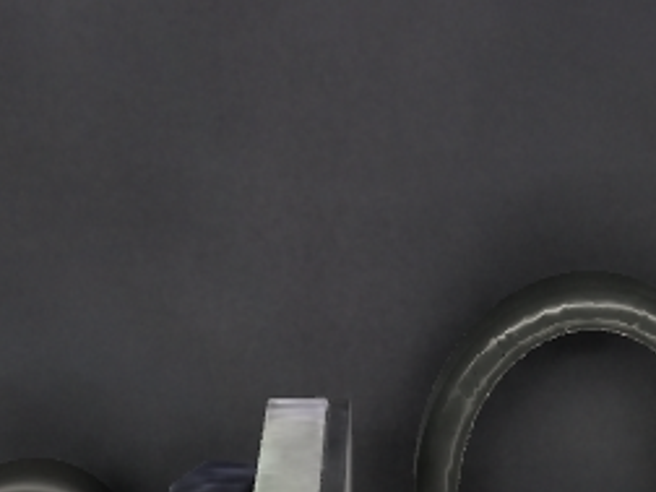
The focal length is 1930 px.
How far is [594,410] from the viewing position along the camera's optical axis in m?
0.168

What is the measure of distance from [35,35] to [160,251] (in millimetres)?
21

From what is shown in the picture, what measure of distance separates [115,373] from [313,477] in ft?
0.119

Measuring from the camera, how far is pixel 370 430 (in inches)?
6.69

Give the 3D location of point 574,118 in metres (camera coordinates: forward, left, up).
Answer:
(0.160, -0.020, 0.011)

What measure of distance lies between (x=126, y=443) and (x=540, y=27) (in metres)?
0.052

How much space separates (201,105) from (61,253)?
0.059 ft

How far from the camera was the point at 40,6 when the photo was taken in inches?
6.24

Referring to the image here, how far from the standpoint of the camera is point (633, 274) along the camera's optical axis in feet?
0.538

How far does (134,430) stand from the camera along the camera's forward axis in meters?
0.171

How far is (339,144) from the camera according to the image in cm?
16.1

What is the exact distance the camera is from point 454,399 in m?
0.160

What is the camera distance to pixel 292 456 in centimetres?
14.1

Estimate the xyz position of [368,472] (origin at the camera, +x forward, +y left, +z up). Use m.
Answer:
(0.171, -0.004, -0.020)

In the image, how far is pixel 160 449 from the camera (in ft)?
0.562

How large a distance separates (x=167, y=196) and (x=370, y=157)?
0.057 feet

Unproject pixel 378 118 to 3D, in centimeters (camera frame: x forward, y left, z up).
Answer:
(16.0, -0.4, 1.1)
